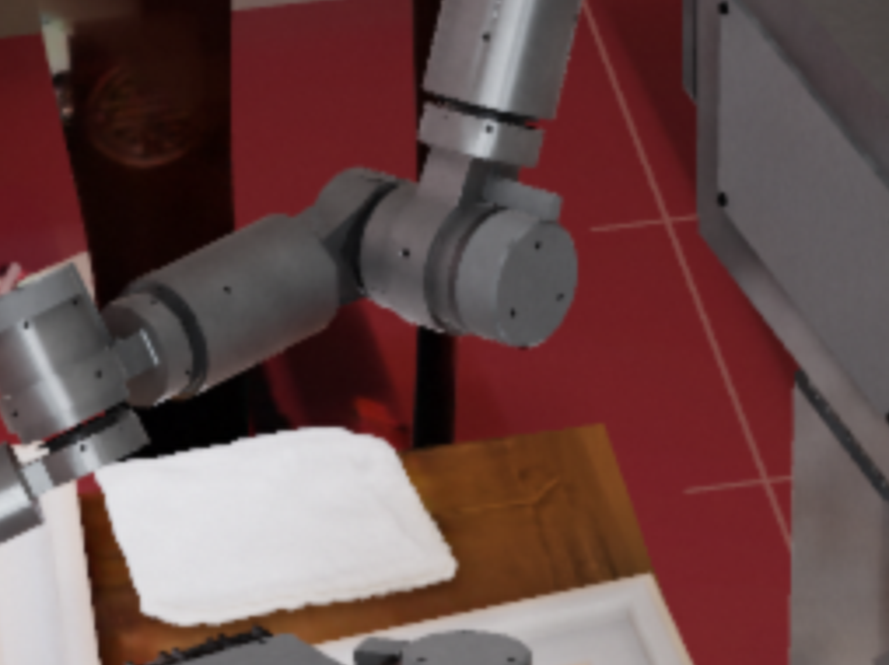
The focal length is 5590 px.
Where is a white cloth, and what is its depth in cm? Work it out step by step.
Pixel: (337, 547)
Endpoints: (122, 552), (418, 497)
Apparent size = sqrt((418 - 122)**2 + (552 - 497)**2) = 301 px
Real size ~ 18.7 cm
Distance from the camera = focal length * real size / apparent size = 5590 * 18.7 / 301 = 347.3 cm
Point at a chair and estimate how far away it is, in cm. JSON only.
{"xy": [138, 96], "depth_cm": 369.0}
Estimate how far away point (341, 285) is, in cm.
321.0
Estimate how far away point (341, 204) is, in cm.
320.5
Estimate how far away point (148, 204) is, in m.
3.741
